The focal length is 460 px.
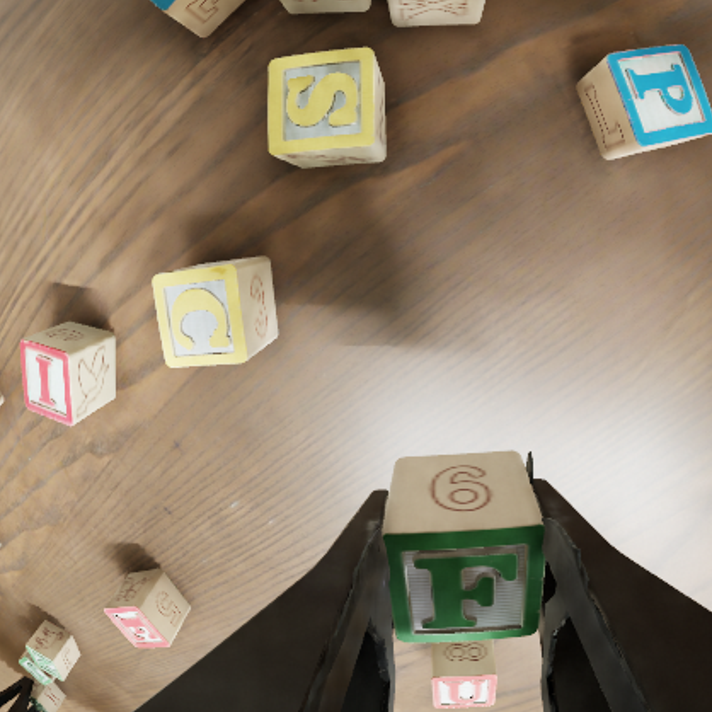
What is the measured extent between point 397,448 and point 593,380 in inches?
3.06

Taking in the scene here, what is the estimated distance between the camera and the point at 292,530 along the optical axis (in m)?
0.188

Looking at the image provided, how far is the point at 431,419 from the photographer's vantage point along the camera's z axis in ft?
0.537

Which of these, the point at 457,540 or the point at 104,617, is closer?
the point at 457,540

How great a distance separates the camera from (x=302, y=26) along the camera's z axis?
0.132 metres

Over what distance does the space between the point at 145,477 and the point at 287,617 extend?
0.563 ft

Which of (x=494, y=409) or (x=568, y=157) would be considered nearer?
(x=568, y=157)

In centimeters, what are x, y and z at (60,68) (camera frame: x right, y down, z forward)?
(-13.6, -12.7, 14.8)

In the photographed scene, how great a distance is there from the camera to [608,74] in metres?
0.097

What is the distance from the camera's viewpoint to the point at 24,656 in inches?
9.40

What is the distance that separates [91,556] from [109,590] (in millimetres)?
26

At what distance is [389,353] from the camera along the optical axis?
0.159 m

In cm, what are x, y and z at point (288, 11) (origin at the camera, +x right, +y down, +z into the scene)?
(-2.8, -12.0, 12.8)

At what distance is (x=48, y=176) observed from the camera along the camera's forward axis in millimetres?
162

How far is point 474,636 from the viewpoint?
0.078m

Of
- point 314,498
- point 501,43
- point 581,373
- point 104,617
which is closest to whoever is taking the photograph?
point 501,43

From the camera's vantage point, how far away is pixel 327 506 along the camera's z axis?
0.181 meters

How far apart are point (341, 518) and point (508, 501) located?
0.118 meters

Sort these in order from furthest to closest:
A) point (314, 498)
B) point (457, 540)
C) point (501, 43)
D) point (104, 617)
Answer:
point (104, 617), point (314, 498), point (501, 43), point (457, 540)

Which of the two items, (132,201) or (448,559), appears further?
(132,201)

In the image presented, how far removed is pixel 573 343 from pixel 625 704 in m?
0.134

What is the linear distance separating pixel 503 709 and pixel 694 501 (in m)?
0.176

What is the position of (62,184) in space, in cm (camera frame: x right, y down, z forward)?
(-12.9, -7.4, 16.2)
